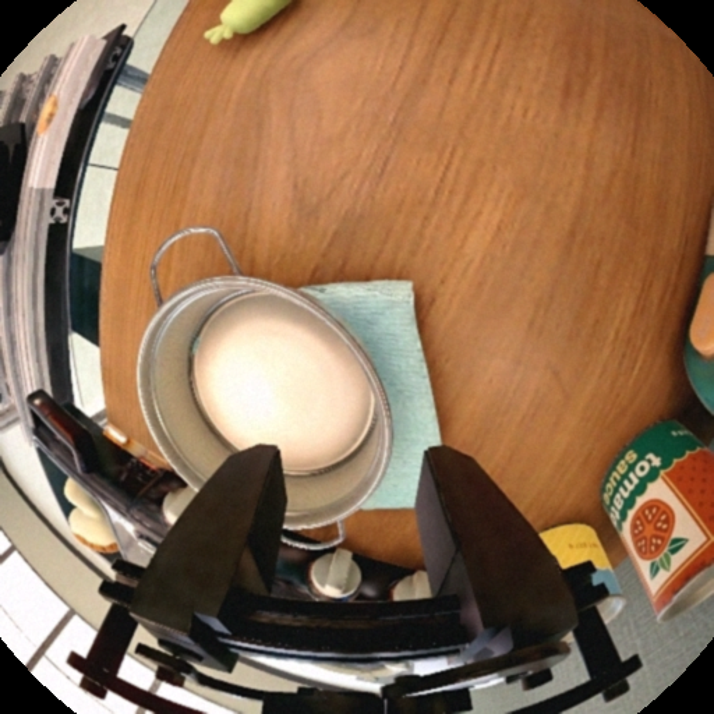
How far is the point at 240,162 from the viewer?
0.346 ft

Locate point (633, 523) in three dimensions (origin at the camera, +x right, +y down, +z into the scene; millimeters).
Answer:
(125, 75, 87)

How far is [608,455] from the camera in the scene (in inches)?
4.65

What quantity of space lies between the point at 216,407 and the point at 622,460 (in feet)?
0.660

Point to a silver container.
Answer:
(276, 378)

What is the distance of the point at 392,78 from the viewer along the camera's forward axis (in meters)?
0.086

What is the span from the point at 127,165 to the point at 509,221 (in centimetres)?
18.5

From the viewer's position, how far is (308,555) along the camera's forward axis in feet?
0.502

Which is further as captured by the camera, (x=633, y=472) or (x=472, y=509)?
(x=633, y=472)

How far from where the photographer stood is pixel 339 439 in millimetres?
129

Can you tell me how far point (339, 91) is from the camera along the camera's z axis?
0.296 ft

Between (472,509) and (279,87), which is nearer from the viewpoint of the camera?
(472,509)

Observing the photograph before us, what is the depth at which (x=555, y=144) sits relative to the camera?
8.3cm

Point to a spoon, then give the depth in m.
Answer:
[248, 21], 0.071 m

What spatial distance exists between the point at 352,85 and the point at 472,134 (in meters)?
0.050

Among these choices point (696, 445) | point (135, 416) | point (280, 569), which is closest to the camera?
point (696, 445)

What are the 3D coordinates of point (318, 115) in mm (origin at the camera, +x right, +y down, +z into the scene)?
(-15, -93, 95)

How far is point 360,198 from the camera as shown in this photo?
104 millimetres

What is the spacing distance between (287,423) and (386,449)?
5.5cm
